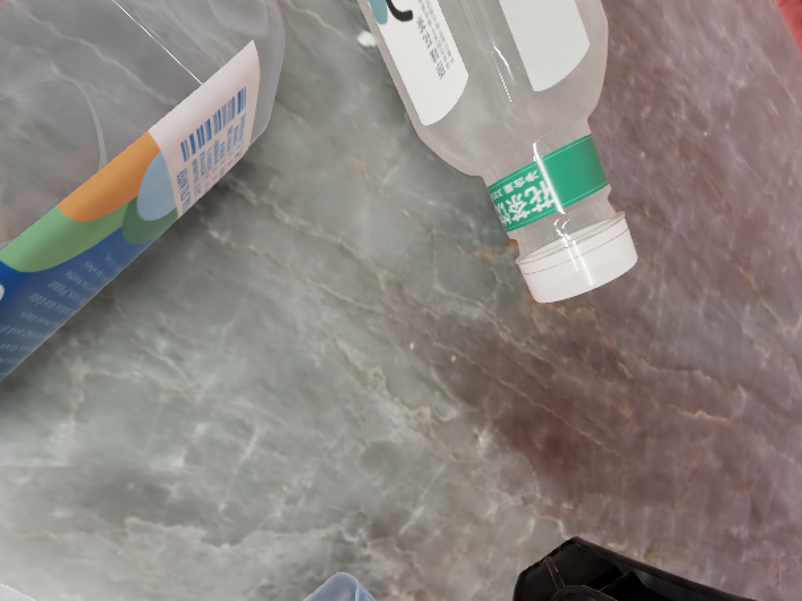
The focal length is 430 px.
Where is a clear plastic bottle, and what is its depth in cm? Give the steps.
Location: (451, 56)
Edges: (413, 127), (607, 40)
Size in pixels = √((607 - 413)² + (127 - 40)²) = 213 px
Physical size ≈ 6.6 cm
Depth = focal length × physical size / size in pixels = 430 × 6.6 / 213 = 13.3 cm
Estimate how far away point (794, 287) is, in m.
0.30
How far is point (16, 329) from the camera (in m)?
0.08
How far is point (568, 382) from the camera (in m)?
0.20
